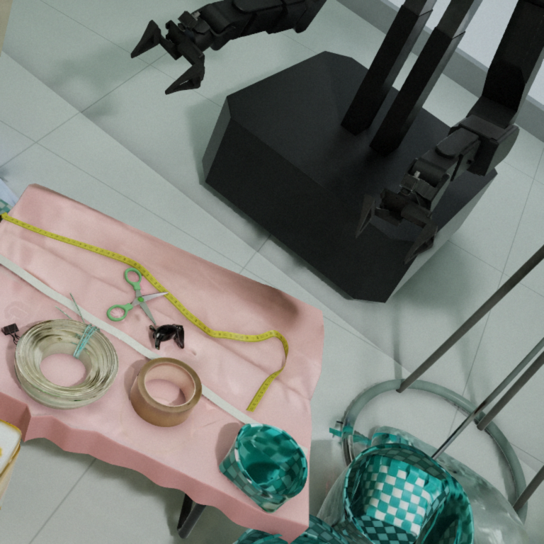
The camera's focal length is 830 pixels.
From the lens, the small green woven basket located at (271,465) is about 1.25 m away.
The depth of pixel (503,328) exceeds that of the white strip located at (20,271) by 0.87 m.
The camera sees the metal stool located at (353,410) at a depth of 1.77 m.
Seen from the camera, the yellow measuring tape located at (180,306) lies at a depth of 1.41 m.
